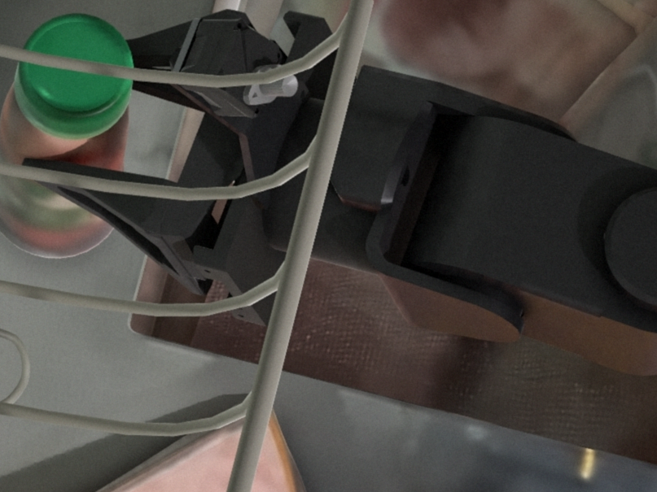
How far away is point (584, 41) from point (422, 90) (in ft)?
1.629

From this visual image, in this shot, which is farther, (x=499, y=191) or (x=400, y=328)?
(x=400, y=328)

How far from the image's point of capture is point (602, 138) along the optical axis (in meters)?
1.441

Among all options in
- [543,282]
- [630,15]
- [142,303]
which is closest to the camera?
[142,303]

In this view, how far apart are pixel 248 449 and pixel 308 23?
0.487m

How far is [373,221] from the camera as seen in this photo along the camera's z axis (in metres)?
1.035

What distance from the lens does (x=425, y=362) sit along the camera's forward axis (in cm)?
152.8

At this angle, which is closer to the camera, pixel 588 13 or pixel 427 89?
pixel 427 89

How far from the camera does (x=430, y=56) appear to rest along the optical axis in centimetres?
153.7

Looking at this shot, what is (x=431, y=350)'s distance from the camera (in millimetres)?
1528

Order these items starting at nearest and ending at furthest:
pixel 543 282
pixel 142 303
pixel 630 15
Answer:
pixel 142 303, pixel 543 282, pixel 630 15

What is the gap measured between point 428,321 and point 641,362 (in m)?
0.077

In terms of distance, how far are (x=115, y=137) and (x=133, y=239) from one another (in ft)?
0.127

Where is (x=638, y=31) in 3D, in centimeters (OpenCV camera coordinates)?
(16.0, -11.1, 152.0)

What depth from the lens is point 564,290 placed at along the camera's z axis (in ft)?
3.317

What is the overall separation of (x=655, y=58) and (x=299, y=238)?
2.823 feet

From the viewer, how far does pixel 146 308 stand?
67.4cm

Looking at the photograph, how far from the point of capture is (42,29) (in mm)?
1059

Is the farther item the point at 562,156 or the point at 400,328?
the point at 400,328

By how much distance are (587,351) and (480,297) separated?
56 millimetres

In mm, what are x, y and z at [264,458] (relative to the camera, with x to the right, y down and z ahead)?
(-26, 85, 1184)

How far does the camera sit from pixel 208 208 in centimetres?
104.4

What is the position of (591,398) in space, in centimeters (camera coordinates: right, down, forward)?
(13.7, 8.0, 153.6)
